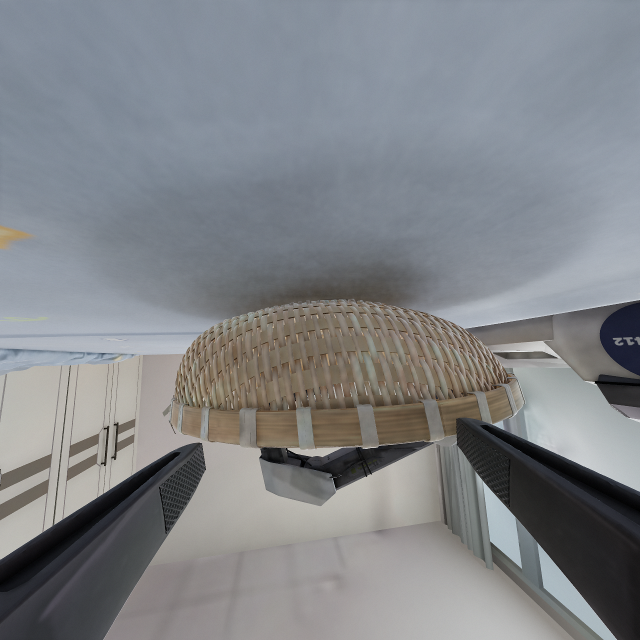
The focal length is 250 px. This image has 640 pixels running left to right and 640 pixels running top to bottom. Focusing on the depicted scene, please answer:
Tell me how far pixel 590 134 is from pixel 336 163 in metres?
0.056

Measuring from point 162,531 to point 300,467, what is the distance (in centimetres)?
47.8

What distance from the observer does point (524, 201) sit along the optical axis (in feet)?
0.262

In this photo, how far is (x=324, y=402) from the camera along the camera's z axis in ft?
0.360

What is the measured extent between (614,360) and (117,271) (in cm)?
43.5

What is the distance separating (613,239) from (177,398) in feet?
0.786

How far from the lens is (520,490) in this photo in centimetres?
6.4

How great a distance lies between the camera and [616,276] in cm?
16.7

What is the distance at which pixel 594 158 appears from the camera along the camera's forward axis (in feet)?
0.205

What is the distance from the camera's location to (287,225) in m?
0.089

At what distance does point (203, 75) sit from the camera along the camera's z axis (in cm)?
4.2

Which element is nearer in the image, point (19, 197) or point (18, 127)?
point (18, 127)

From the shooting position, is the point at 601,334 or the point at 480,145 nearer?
the point at 480,145

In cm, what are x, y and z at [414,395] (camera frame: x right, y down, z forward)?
(4.2, 3.4, 11.2)

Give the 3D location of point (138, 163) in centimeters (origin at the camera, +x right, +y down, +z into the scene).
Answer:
(-4.3, -3.7, 5.9)

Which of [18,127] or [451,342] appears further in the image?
[451,342]

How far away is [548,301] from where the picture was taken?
0.769 feet
